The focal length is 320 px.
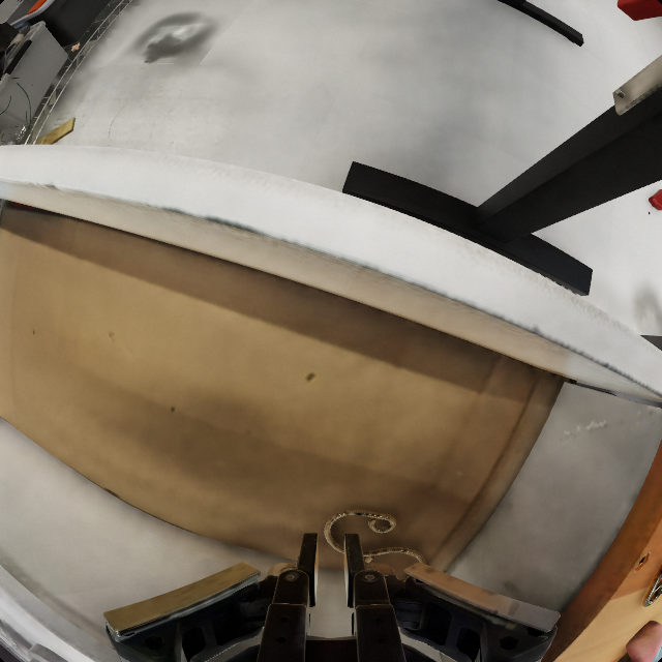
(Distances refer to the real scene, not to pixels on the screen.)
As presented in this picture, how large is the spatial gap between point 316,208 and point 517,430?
0.429 ft

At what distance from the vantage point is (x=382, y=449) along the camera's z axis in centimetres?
13.4

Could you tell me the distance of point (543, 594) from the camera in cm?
7.0

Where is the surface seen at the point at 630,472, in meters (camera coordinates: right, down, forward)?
(0.095, 0.045, 0.062)

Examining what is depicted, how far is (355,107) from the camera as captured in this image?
600mm

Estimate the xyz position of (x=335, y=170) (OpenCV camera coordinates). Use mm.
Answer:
(10, -333, 606)

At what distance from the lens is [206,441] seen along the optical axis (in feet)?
0.44

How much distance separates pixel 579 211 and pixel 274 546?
1.687 feet

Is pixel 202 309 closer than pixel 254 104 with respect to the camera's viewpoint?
Yes

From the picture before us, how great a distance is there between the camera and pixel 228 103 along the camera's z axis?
59.8 cm

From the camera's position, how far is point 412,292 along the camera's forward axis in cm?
6.2

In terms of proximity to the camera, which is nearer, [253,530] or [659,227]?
[253,530]

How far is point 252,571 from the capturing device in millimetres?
90

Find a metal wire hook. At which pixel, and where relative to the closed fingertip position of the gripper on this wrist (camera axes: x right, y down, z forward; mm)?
(392, 527), offset (31, -10, 2)

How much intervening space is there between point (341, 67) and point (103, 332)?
2.641 ft

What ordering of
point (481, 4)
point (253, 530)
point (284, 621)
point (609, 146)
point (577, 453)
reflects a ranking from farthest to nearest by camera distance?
point (481, 4) → point (609, 146) → point (253, 530) → point (577, 453) → point (284, 621)

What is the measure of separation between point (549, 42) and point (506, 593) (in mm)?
1378

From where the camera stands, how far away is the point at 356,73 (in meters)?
0.60
